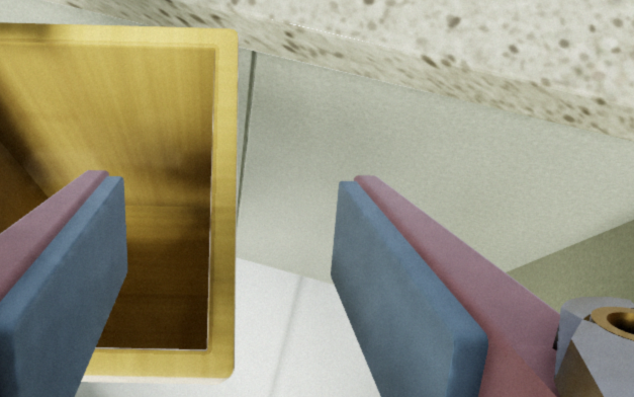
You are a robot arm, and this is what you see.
> What distance separates the surface at (177,289) from the camera (centimeters)? Number only.
25.0
> Need depth of the surface at (380,370) from the camera. Give it in centimeters. Number only.
7.7
> Camera distance of the surface at (551,189) (centimeters)? Number only.
55.2
